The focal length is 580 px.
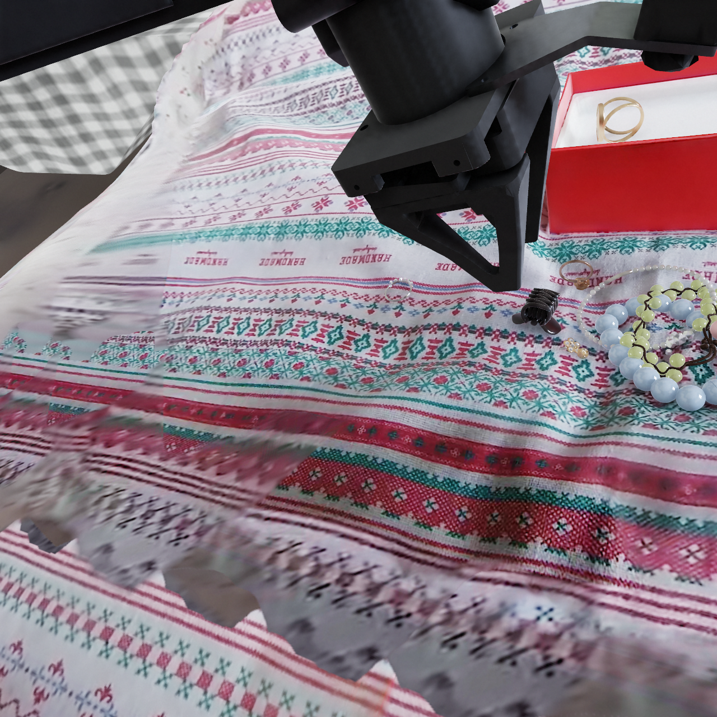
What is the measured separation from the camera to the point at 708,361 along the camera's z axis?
0.866 feet

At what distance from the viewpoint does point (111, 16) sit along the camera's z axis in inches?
8.15

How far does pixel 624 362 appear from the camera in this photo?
0.281 meters

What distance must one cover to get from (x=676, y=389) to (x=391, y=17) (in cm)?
19.4

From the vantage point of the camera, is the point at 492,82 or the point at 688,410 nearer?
the point at 492,82

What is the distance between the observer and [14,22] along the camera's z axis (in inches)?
7.76

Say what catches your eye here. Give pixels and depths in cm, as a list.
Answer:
- light green bead bracelet (638, 342): 28.2 cm
- light blue bead bracelet (694, 394): 25.1 cm

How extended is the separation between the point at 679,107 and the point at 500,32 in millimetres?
197

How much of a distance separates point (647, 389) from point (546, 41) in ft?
0.516

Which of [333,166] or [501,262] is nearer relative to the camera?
[333,166]

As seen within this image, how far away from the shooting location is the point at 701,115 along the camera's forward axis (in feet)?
1.152

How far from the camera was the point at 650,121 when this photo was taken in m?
0.364

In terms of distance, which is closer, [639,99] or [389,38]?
[389,38]

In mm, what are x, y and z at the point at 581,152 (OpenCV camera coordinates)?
(126, -116, 327)

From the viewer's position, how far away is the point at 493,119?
20.4 centimetres

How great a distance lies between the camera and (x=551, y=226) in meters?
0.370

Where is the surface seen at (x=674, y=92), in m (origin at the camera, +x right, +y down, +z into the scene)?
(0.200, -0.168, 0.367)

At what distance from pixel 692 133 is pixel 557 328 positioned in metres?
0.151
